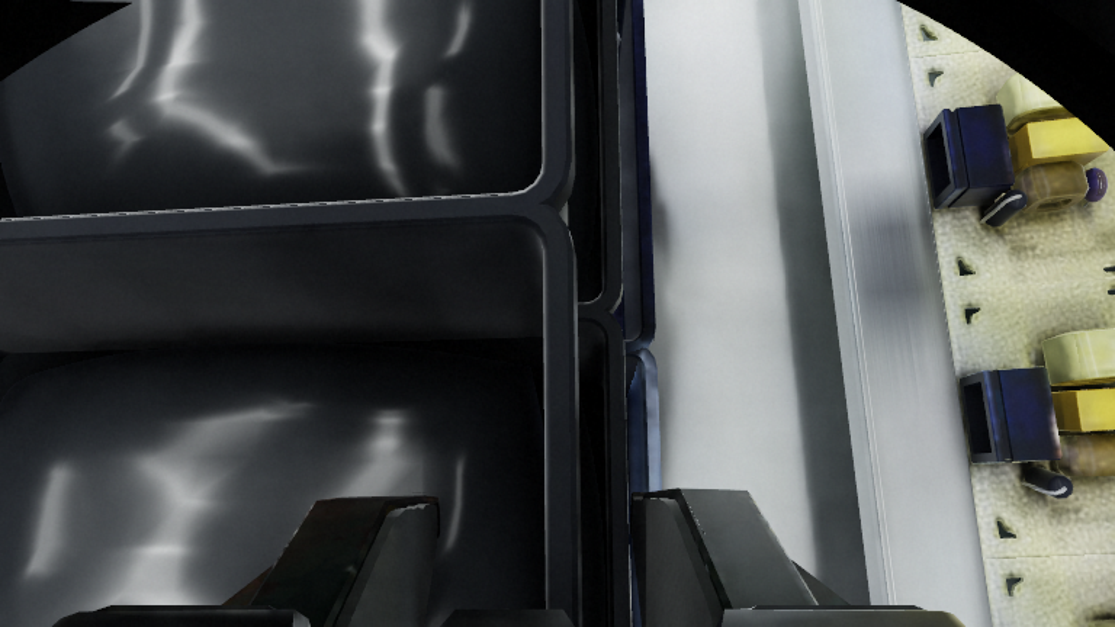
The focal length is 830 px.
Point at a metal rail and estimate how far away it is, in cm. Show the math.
Position in the image: (911, 558)
Opposite edges: (837, 322), (944, 306)
Size in pixels = sqrt((944 - 837)^2 + (322 - 306)^2) = 108 px
Actual size ≈ 2.7 cm
Depth = focal length * actual size / size in pixels = 830 * 2.7 / 108 = 20.8 cm
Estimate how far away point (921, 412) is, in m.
0.204
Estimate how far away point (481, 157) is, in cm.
14.1
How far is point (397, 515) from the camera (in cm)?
8.1
